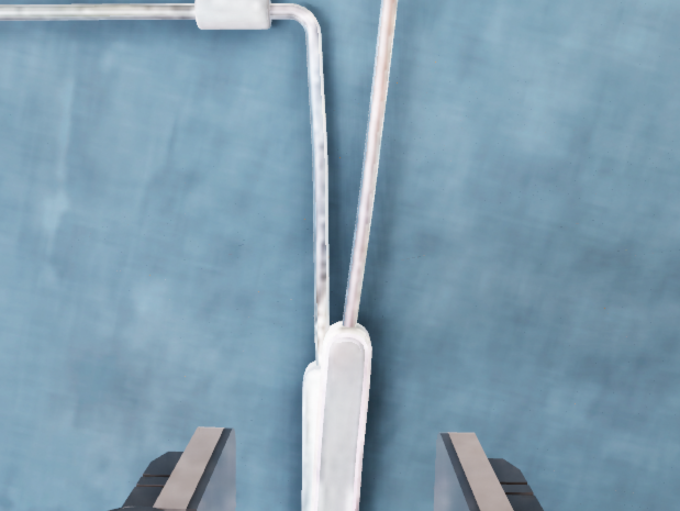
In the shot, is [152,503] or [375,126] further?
[375,126]

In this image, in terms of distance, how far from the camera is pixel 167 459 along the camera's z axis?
0.14 meters

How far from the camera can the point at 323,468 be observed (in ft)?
0.69

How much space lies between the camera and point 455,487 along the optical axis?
0.13 meters

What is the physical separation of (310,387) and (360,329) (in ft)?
0.07

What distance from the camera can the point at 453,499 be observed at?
13.2 centimetres

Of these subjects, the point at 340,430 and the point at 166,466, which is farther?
the point at 340,430

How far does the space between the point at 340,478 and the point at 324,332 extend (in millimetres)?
39

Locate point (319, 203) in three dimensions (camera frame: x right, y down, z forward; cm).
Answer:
(-0.5, -1.3, 20.4)

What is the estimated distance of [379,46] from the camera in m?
0.19

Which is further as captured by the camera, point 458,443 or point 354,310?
point 354,310

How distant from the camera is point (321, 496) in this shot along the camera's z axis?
21.0cm

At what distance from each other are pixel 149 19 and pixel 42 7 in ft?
0.09

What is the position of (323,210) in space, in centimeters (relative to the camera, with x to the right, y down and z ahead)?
(-0.4, -1.2, 20.5)

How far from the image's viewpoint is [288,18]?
0.20 m

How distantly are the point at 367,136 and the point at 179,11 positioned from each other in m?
0.06

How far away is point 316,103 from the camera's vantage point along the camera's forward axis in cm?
20.1
